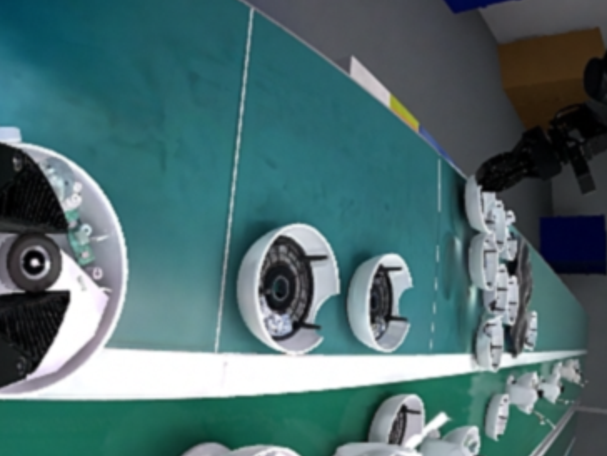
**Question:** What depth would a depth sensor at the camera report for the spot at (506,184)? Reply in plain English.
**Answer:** The depth is 0.826 m.

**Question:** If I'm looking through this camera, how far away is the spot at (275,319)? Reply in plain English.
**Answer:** About 0.426 m from the camera.

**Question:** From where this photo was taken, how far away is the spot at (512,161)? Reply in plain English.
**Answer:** The spot at (512,161) sits about 0.792 m away.

